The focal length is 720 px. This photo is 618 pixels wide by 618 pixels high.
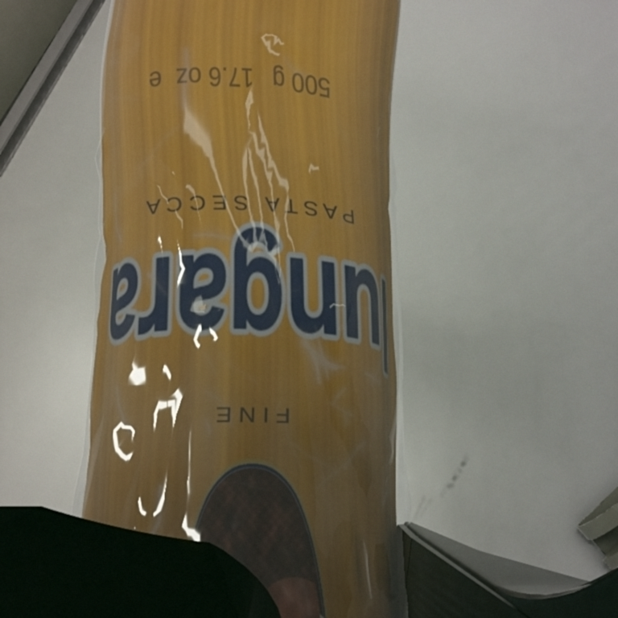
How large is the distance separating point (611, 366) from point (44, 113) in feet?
1.253

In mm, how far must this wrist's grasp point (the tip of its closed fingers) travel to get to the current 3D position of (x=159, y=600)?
114

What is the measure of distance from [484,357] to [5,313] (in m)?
0.279

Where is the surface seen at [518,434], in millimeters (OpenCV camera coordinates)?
(113, 68, 387)

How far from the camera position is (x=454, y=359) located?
40.2 centimetres

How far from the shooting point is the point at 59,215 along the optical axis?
1.448 ft

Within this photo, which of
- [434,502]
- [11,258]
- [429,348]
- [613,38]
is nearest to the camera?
[434,502]

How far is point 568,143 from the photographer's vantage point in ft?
1.458

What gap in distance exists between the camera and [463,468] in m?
0.382

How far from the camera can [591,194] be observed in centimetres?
43.2

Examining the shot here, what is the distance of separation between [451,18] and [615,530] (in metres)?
0.334

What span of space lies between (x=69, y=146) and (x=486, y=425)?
0.308 m

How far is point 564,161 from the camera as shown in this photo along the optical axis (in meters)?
0.440

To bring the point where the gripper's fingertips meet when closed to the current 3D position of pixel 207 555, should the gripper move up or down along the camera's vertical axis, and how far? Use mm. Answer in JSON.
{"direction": "up", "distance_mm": 30}

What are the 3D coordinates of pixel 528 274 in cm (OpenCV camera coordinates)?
(12.8, -2.0, 41.7)

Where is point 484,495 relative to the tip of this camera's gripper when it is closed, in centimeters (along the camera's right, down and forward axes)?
(10.3, 6.2, 24.8)

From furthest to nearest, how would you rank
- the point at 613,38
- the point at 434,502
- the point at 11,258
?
the point at 613,38 → the point at 11,258 → the point at 434,502

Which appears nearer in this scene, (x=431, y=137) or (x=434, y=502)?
(x=434, y=502)

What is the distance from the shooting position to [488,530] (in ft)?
1.217

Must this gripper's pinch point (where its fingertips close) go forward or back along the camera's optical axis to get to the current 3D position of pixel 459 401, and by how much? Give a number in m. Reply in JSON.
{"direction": "forward", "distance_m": 0.265}

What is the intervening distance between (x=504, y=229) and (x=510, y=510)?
0.162m

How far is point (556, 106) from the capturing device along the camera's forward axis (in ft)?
1.487

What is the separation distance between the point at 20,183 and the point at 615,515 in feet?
1.272

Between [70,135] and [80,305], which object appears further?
[70,135]

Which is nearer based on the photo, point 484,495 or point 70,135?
point 484,495

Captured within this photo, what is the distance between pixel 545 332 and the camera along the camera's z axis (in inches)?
15.94

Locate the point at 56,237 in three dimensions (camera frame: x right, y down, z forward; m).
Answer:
(-0.154, -0.043, 0.436)
